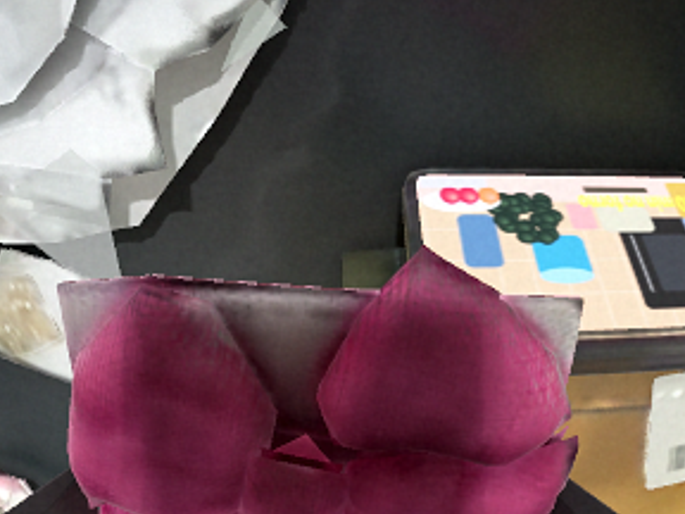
Out of the spot at pixel (638, 89) and the magenta bows located at (220, 458), the one further from the camera is the spot at pixel (638, 89).
A straight line from the spot at pixel (293, 417) to the magenta bows located at (220, 458) would be 14 mm long.
Straight-line distance, the spot at pixel (638, 89) to the spot at pixel (443, 362): 165 mm.
